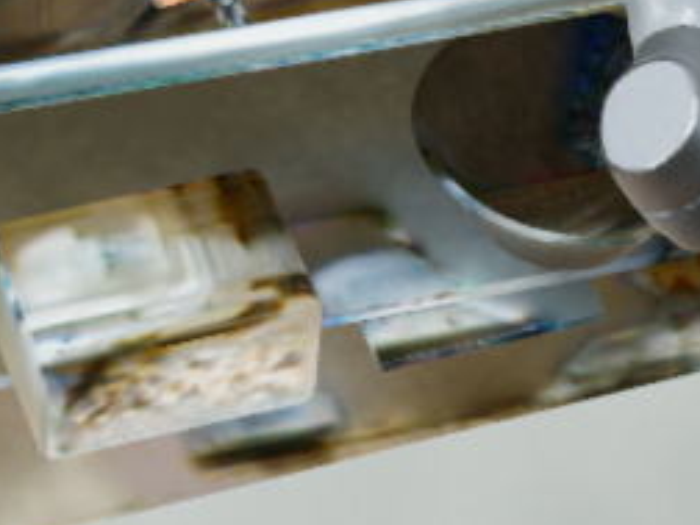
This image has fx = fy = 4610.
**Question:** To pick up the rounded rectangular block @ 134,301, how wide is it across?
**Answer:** 0.30 m

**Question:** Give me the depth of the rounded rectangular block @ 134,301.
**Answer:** 4.21 m

